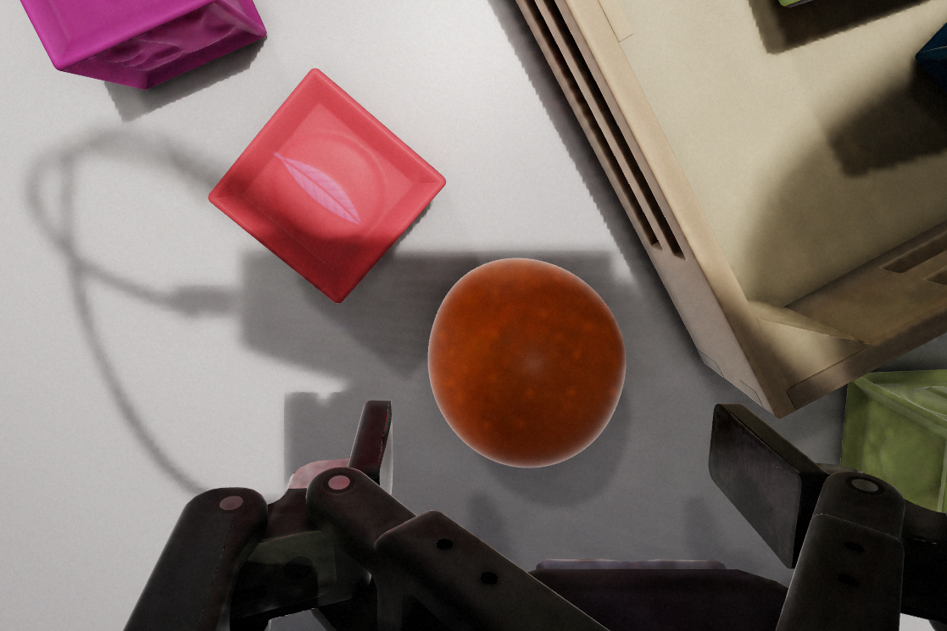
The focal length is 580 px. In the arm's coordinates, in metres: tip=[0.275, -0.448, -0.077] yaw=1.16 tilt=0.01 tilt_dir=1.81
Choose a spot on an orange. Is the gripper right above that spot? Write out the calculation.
Orange: pixel (561, 365)
Spot straight below the gripper: (537, 400)
Gap right in the picture ≈ 0.008 m
Gap up in the picture ≈ 0.010 m
Picture right, in the arm's axes = (cos(yaw), sin(yaw)) = (cos(1.16), sin(1.16)) = (0.399, 0.917)
Picture up, in the arm's axes = (-sin(yaw), cos(yaw)) = (-0.917, 0.399)
Move = gap right * picture right + gap up * picture up = 0.008 * (0.399, 0.917) + 0.010 * (-0.917, 0.399) = (-0.006, 0.011) m
Target = tip + move = (0.275, -0.448) + (-0.006, 0.011) = (0.269, -0.437) m
Distance to move = sqrt((-0.006)^2 + 0.011^2) = 0.013 m
Lined up (within 0.02 m)? 0.013 < 0.02, so yes
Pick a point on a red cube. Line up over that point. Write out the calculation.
Red cube: pixel (306, 163)
Spot straight below the gripper: (537, 400)
Gap right in the picture ≈ -0.072 m
Gap up in the picture ≈ 0.069 m
Picture right, in the arm's axes = (cos(yaw), sin(yaw)) = (cos(1.16), sin(1.16)) = (0.399, 0.917)
Picture up, in the arm's axes = (-sin(yaw), cos(yaw)) = (-0.917, 0.399)
Move = gap right * picture right + gap up * picture up = -0.072 * (0.399, 0.917) + 0.069 * (-0.917, 0.399) = (-0.092, -0.038) m
Target = tip + move = (0.275, -0.448) + (-0.092, -0.038) = (0.183, -0.486) m
Distance to move = sqrt((-0.092)^2 + (-0.038)^2) = 0.100 m
Lined up to begin with (within 0.02 m)? 0.100 >= 0.02, so no
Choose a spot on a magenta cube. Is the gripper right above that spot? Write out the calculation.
Magenta cube: pixel (144, 8)
Spot straight below the gripper: (537, 400)
Gap right in the picture ≈ -0.119 m
Gap up in the picture ≈ 0.114 m
Picture right, in the arm's axes = (cos(yaw), sin(yaw)) = (cos(1.16), sin(1.16)) = (0.399, 0.917)
Picture up, in the arm's axes = (-sin(yaw), cos(yaw)) = (-0.917, 0.399)
Move = gap right * picture right + gap up * picture up = -0.119 * (0.399, 0.917) + 0.114 * (-0.917, 0.399) = (-0.152, -0.064) m
Target = tip + move = (0.275, -0.448) + (-0.152, -0.064) = (0.123, -0.512) m
Distance to move = sqrt((-0.152)^2 + (-0.064)^2) = 0.165 m
Lined up (within 0.02 m)? 0.165 >= 0.02, so no
